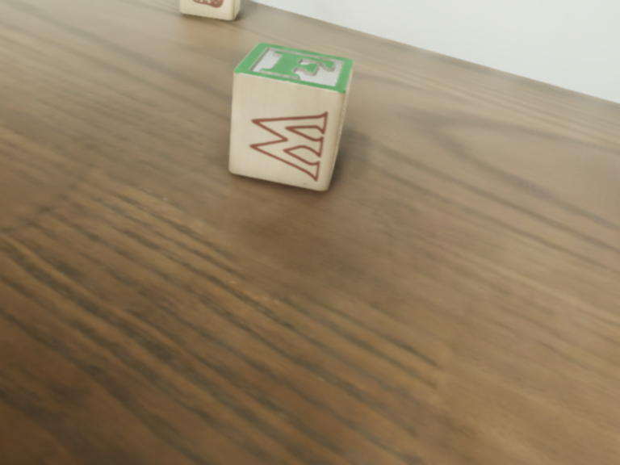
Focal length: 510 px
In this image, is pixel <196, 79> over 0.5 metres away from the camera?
no
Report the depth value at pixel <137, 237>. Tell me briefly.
Pixel <137, 237> is at a depth of 0.120 metres.
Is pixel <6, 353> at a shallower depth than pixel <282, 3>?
yes
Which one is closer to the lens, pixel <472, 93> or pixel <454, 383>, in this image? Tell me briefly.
Depth-wise, of pixel <472, 93> and pixel <454, 383>, the nearer is pixel <454, 383>.
